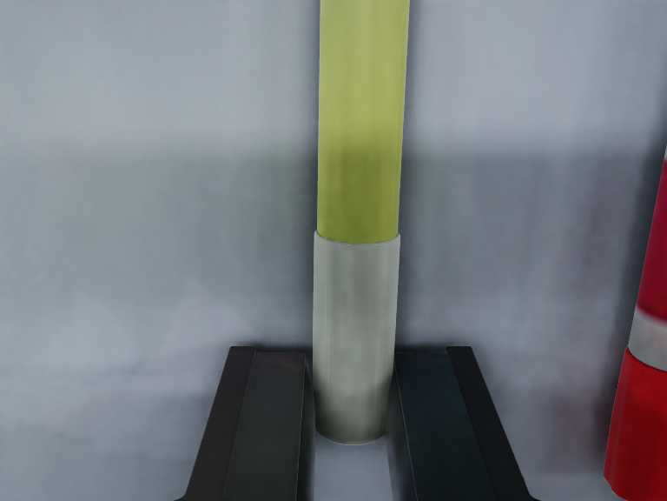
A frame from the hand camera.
In this image, is the spot at [321, 193] over 5 centimeters away from the camera?
Answer: yes
Depth estimate for the yellow highlighter at [371, 165], please. Report lengths in centimetres.
Answer: 10.0 centimeters
Give me the range from the camera to the spot at [325, 140]. Report lengths in centimetres.
Answer: 10.2 centimeters
What distance is the spot at [226, 298] from the camera at, in centimetres?
Answer: 12.3 centimeters
